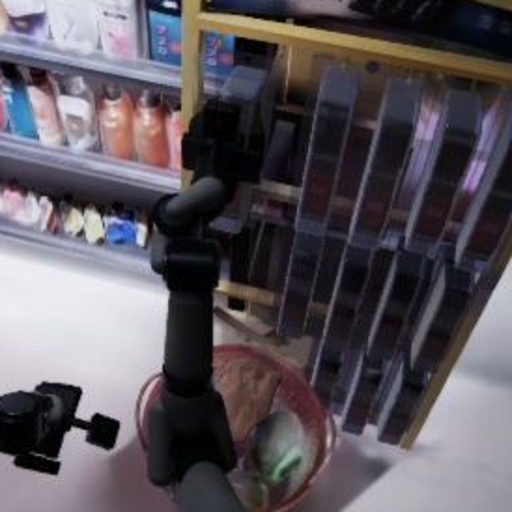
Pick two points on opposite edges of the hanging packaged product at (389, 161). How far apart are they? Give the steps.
Actual span ≈ 8.2 cm
Edge pixels: (356, 153), (414, 167)
Span in pixels = √((414 − 356)² + (167 − 153)²) = 60 px
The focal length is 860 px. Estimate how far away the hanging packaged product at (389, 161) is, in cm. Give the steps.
Distance from the camera = focal length × actual span / span in pixels = 860 × 8.2 / 60 = 117.5 cm
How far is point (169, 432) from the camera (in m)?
1.08
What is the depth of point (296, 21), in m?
1.26
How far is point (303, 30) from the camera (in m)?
1.10
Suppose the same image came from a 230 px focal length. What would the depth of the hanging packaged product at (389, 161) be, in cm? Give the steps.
Distance from the camera = focal length × actual span / span in pixels = 230 × 8.2 / 60 = 31.4 cm
